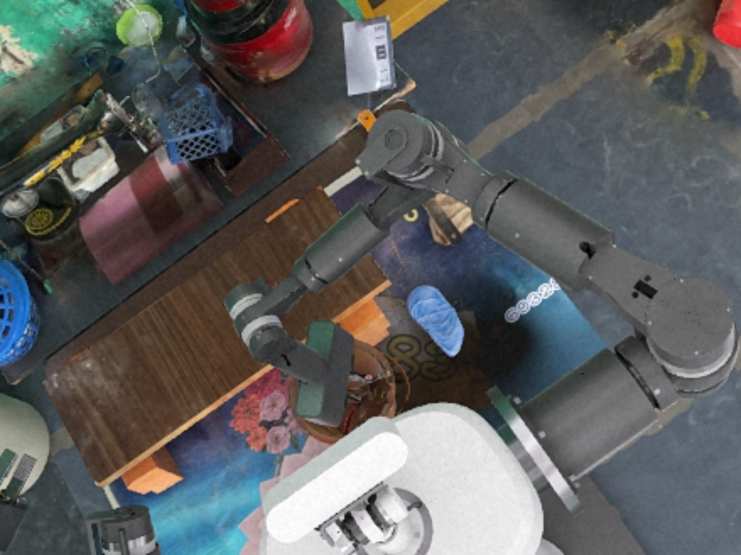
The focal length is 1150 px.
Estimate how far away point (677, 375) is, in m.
1.305
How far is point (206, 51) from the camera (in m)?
2.147
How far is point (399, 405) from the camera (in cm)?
196.7
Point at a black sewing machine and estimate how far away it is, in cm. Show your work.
Pixel: (34, 179)
Opposite edges: (8, 223), (146, 122)
Apparent size = sqrt((146 - 8)^2 + (223 - 122)^2) = 171 px
Real size ≈ 32.5 cm
Distance from the camera = focal length * real size / apparent size = 1150 * 32.5 / 171 = 218.6 cm
